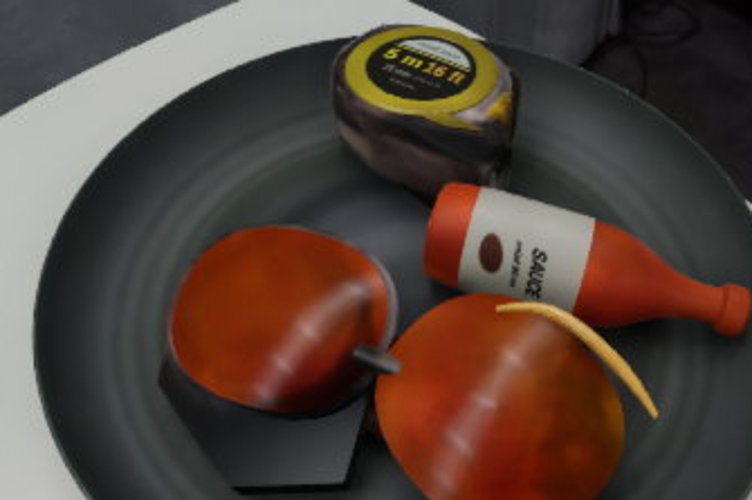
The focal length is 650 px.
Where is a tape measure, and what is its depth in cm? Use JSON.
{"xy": [461, 124], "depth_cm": 21.3}
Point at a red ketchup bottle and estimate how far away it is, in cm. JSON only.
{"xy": [515, 241], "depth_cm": 19.3}
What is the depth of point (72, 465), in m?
0.163
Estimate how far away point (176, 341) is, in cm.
20.1
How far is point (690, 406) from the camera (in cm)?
18.3
